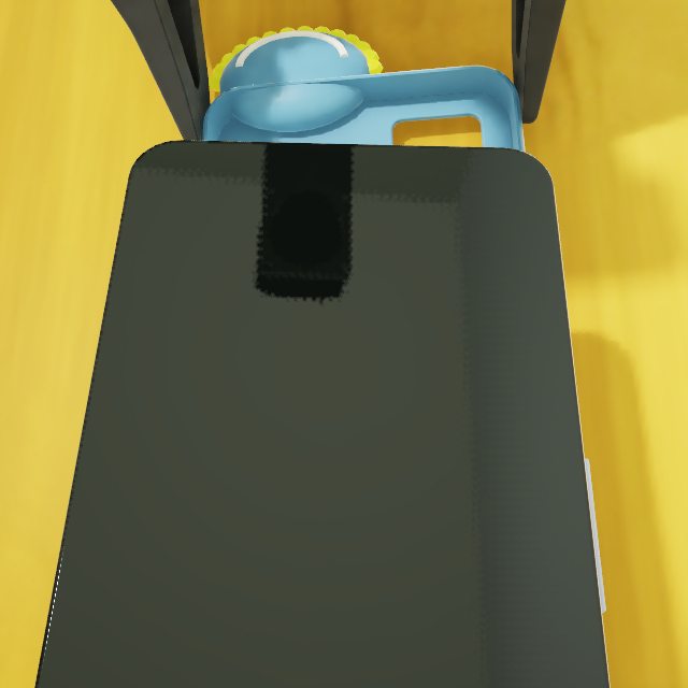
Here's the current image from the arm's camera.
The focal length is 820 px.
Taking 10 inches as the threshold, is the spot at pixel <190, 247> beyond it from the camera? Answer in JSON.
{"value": false}

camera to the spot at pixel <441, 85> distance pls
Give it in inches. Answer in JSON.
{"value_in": 8.2}

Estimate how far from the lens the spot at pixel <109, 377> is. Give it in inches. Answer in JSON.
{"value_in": 4.9}

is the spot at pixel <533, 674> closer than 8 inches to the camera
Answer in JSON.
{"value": true}

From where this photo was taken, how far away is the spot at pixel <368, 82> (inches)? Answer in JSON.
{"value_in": 8.1}

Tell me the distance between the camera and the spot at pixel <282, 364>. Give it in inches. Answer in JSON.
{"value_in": 4.9}

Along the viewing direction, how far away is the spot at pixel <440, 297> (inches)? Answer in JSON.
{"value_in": 5.1}

